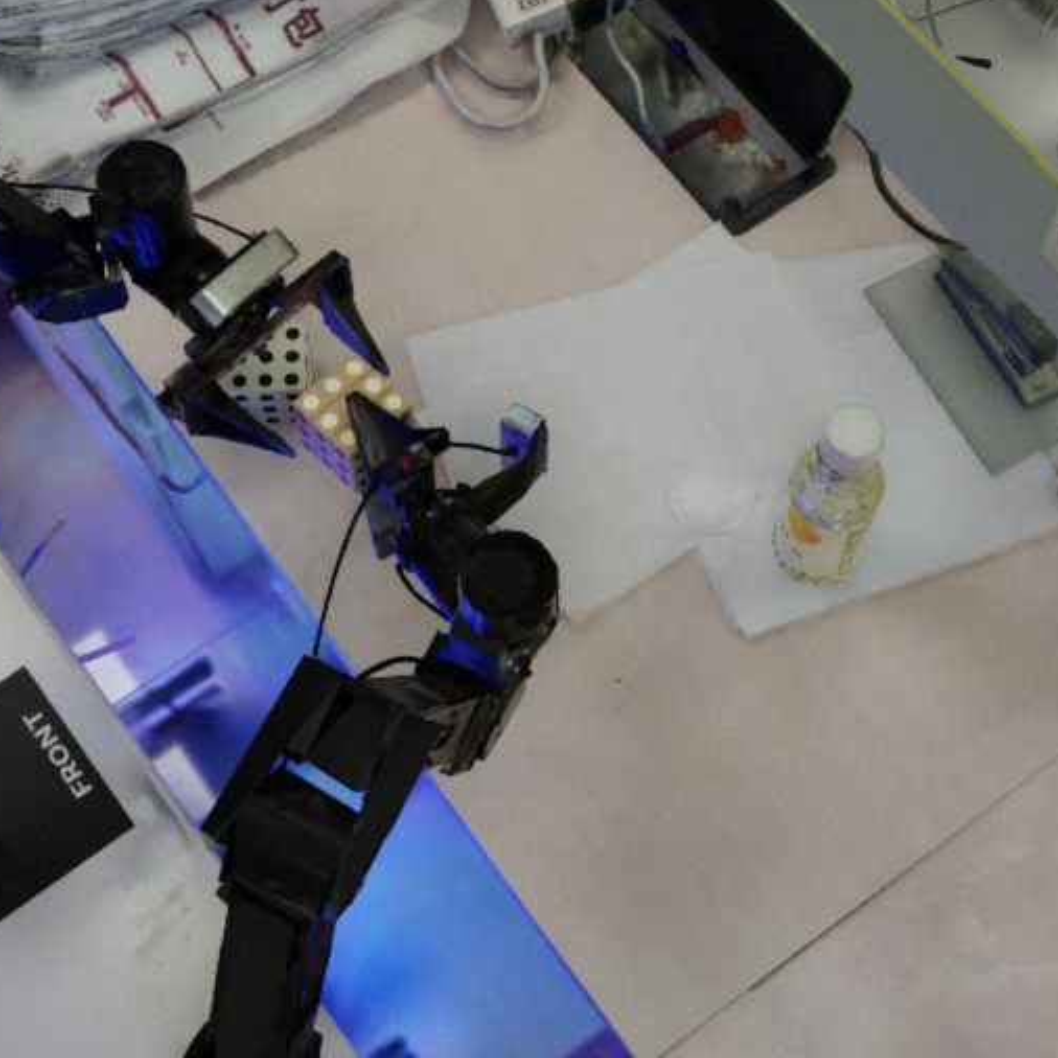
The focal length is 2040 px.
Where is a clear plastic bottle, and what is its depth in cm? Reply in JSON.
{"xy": [810, 538], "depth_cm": 142.5}
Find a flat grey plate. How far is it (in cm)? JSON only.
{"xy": [931, 333], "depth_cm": 158.4}
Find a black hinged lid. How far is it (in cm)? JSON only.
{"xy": [732, 30], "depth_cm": 167.9}
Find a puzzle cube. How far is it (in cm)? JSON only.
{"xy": [312, 406], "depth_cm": 135.5}
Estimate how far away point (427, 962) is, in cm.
212.7
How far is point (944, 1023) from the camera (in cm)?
136.3
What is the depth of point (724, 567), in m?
1.50
